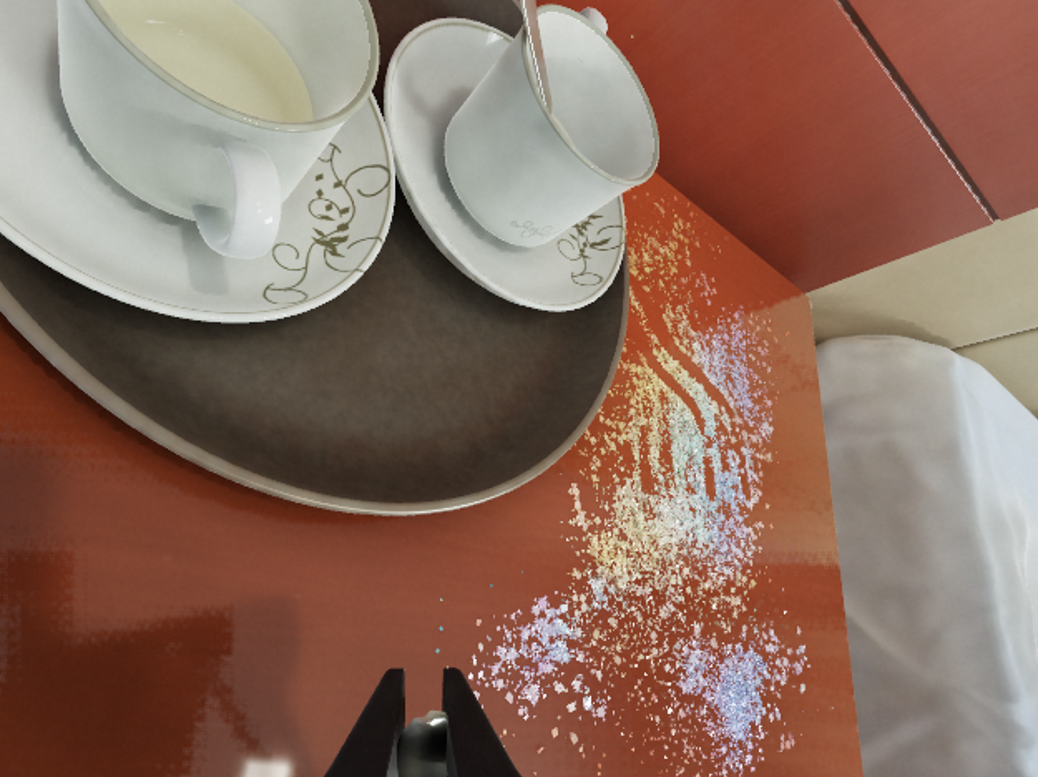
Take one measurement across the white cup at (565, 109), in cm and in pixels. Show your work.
True span ≈ 8.7 cm
Opposite edges: (451, 180), (632, 68)
Span in the image = sqrt((632 - 451)^2 + (180 - 68)^2) = 213 px
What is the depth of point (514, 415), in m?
0.24
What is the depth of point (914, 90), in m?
0.30
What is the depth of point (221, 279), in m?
0.17
